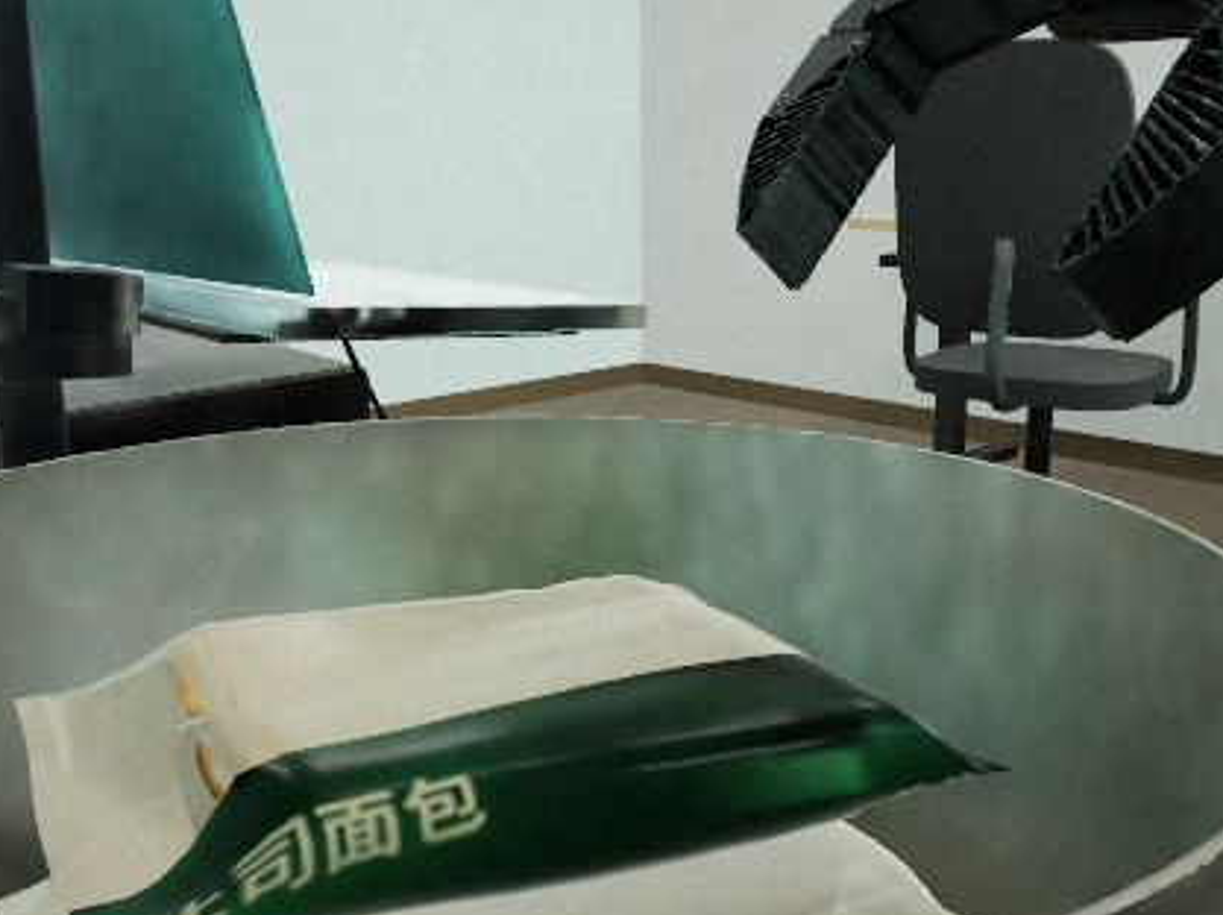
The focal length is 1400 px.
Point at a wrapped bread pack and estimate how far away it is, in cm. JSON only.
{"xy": [473, 746], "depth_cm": 22.1}
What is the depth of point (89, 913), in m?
0.206
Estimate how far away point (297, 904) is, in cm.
20.3
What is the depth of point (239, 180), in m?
0.792
